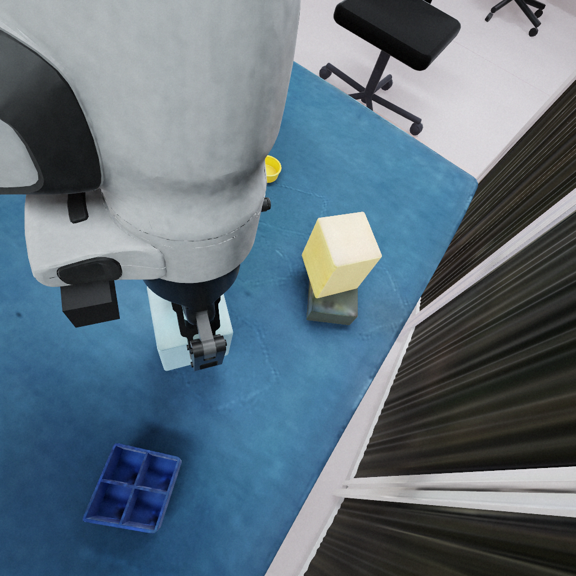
- Not the pixel distance, the real one: how far is the blue square container at (140, 502) from the yellow cube at (349, 260)?
- Approximately 12.9 inches
- What distance separates the yellow cube at (349, 260) from the camera?
- Approximately 17.0 inches
- What's the 3D distance point (433, 28) to point (190, 261)?
- Approximately 71.0 inches
